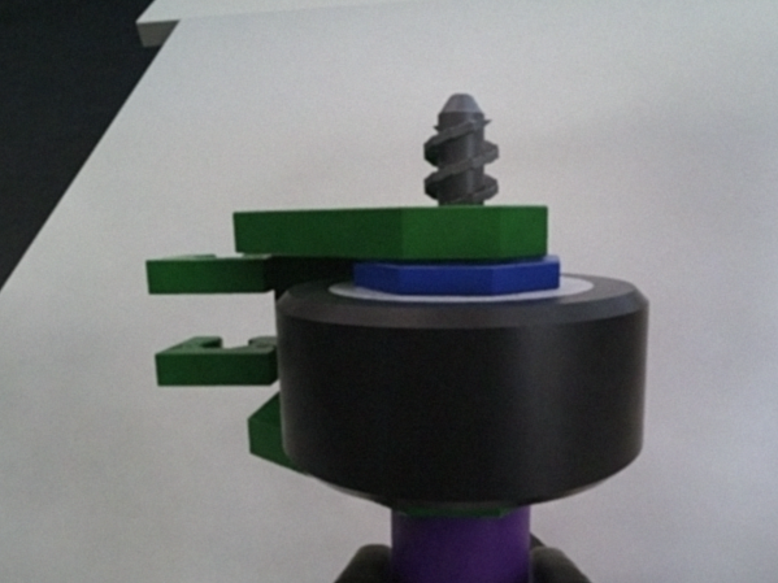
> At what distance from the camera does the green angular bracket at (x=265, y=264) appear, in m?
around 0.131 m
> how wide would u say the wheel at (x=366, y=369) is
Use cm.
around 2.6 cm
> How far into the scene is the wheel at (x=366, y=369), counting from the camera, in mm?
around 78 mm
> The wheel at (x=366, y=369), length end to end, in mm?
around 49 mm
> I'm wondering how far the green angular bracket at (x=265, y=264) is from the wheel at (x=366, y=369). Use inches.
around 2.4 in
